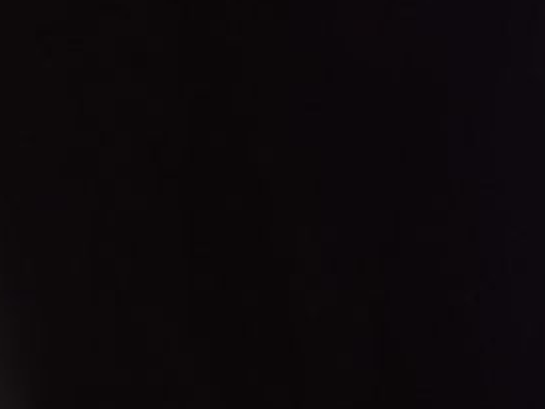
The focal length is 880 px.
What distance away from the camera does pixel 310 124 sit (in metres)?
0.050

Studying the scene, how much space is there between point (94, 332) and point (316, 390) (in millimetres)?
15

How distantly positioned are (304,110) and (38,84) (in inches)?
0.70

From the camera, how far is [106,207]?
2.16 inches

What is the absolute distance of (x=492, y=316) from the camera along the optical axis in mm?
49

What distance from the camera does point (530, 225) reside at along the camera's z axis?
4.9 cm

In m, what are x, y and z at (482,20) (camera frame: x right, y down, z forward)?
(0.012, -0.010, 0.049)

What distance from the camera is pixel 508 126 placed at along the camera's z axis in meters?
0.049

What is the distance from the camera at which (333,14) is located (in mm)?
50

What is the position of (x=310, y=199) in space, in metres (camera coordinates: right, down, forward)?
(0.002, 0.000, 0.051)

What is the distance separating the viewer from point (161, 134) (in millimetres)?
53

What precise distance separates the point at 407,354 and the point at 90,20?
2.8cm

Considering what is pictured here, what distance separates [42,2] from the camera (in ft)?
0.182

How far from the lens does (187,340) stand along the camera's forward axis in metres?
0.053

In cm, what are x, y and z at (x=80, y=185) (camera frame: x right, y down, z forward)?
(-1.2, -0.1, 5.5)

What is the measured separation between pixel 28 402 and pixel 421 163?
31mm
